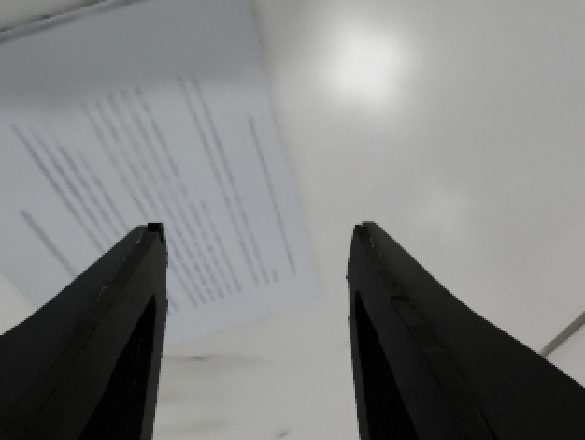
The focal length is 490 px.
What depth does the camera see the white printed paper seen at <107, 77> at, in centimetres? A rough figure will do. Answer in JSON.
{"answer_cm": 18}
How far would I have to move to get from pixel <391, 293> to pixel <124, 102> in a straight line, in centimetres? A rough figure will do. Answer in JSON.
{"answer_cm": 15}
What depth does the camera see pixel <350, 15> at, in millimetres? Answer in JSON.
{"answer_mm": 190}
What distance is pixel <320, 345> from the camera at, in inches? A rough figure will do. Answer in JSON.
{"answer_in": 14}
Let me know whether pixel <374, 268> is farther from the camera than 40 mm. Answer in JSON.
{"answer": true}
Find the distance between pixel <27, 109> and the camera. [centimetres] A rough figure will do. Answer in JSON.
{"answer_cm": 18}
